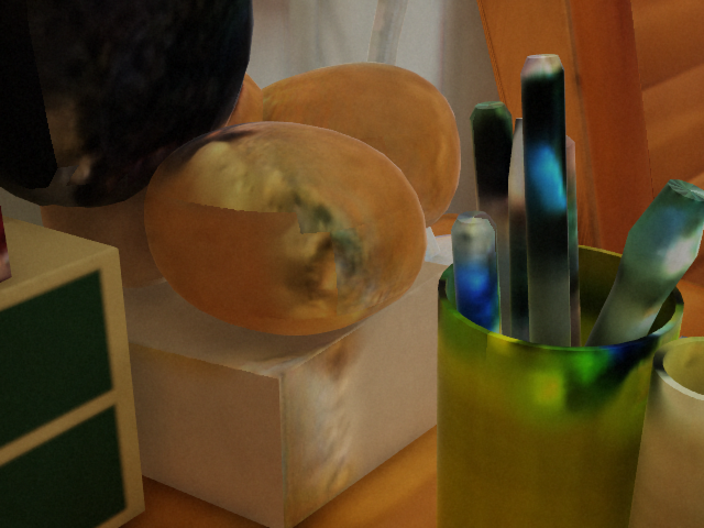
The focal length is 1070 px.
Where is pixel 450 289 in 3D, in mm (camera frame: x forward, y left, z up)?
(299, -28, -7)

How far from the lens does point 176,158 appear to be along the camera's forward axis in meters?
0.363

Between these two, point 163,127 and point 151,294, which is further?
point 151,294

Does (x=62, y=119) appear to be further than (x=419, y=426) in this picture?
No

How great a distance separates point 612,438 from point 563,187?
65 mm

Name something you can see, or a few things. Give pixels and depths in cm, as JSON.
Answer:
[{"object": "black marker", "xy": [535, 108], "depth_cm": 26.3}, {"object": "grey-green pen", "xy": [659, 237], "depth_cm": 26.7}, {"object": "blue pen", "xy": [472, 292], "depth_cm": 27.0}]

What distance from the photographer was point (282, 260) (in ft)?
1.100

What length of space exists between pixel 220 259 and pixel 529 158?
121mm

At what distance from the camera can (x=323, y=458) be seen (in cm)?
39.3

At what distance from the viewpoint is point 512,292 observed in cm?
29.3

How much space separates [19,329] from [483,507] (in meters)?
0.152

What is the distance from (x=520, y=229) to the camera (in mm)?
287

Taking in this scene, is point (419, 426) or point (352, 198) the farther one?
point (419, 426)

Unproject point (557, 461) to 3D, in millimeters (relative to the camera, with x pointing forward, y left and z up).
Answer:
(272, -52, -50)

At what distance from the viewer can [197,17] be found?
0.372m

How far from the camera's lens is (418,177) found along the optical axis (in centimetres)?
43.6

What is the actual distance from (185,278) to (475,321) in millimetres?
128

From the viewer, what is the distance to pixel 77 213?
401 millimetres
